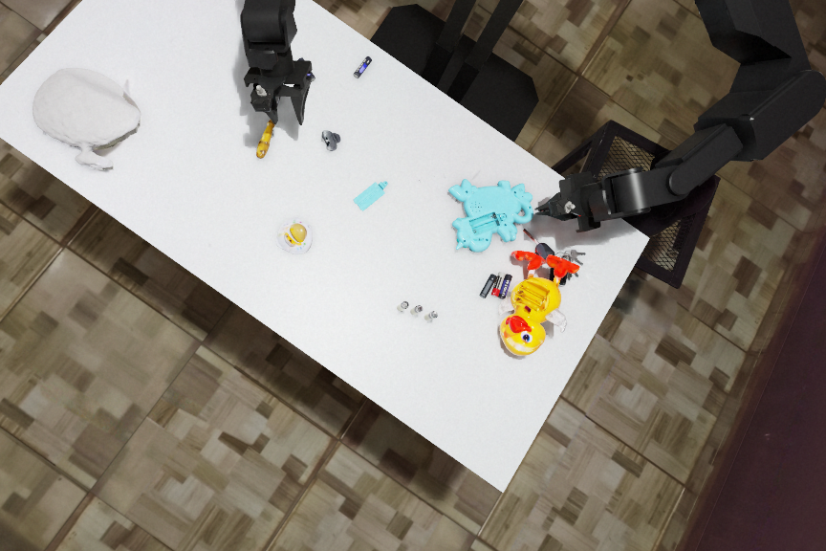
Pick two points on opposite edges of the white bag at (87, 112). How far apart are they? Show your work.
Actual size ≈ 15.3 cm
Edges: (62, 142), (115, 82)
Size in the image = √((115 - 62)² + (142 - 82)²) = 80 px
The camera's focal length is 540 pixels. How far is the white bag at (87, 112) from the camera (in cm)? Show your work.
Distance from the camera = focal length × actual size / size in the image = 540 × 15.3 / 80 = 103.3 cm
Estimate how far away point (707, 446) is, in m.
2.02
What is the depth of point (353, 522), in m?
1.82
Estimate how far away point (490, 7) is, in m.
2.23
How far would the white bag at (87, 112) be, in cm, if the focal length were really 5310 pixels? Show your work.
Distance from the camera = focal length × actual size / size in the image = 5310 × 15.3 / 80 = 1015.5 cm
